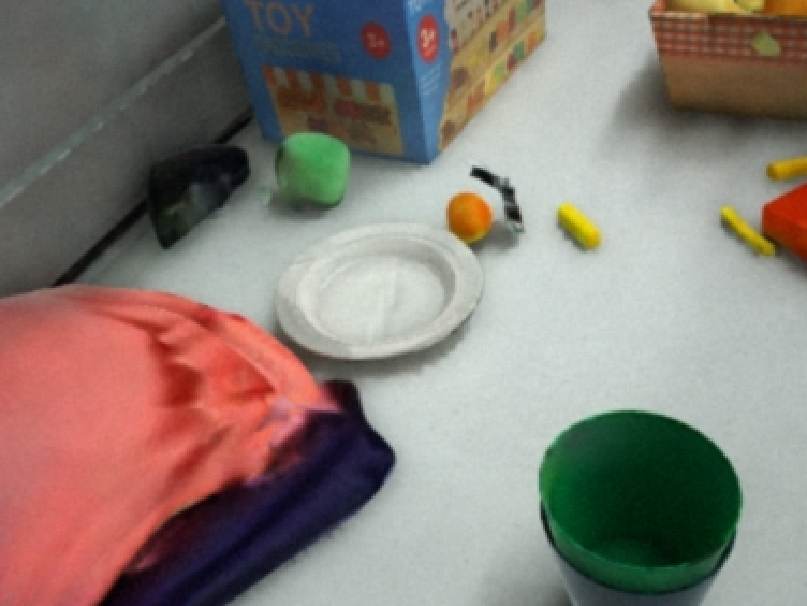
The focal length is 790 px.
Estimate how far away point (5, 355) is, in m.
0.50
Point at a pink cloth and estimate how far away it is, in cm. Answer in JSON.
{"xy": [28, 484], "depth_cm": 44.4}
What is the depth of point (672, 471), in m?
0.36
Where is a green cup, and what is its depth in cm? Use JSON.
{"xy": [627, 471], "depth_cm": 37.1}
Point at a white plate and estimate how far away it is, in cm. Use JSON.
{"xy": [325, 293], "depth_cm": 60.6}
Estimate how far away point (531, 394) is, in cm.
49.8
